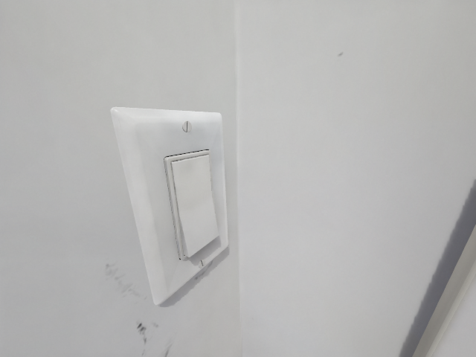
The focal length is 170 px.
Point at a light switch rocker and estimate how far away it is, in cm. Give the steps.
Position in the image: (191, 213)
Opposite edges: (189, 157), (202, 248)
Span in the image = sqrt((202 - 189)^2 + (248 - 157)^2) = 92 px
Actual span: about 6.2 cm
Distance = focal length * actual span / span in the image = 170 * 6.2 / 92 = 11.5 cm
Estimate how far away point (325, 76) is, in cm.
10.0
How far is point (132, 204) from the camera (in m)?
0.085
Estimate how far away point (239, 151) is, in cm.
15.1
